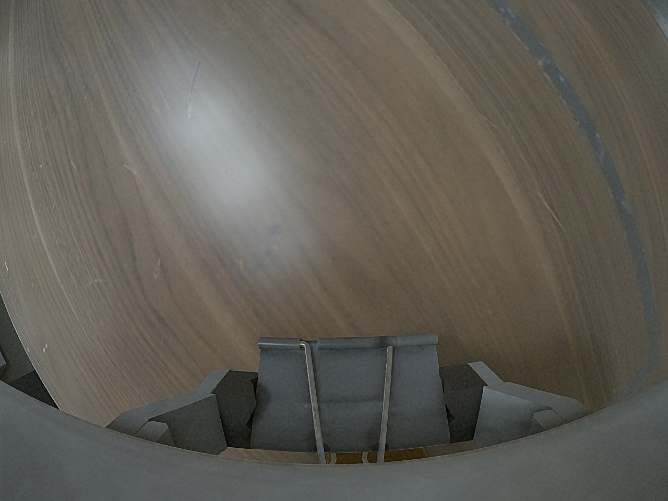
What depth would a depth sensor at the camera report for the binder clip at <350, 381>?
(a) 49mm
(b) 77mm
(b)

Quick check: how far is the binder clip at <350, 381> from pixel <526, 175>?
(a) 87mm
(b) 150mm
(b)

Tell me by how much pixel <327, 170> is farther from the camera than pixel <476, 380>.
(a) 82mm
(b) 54mm
(c) 36mm
(d) 125mm
(a)

Which is nearest the camera out of pixel <312, 399> and pixel <338, 100>?
(a) pixel <338, 100>
(b) pixel <312, 399>
(b)

How far does the camera sit from pixel <191, 384>?
(a) 353mm
(b) 162mm
(b)

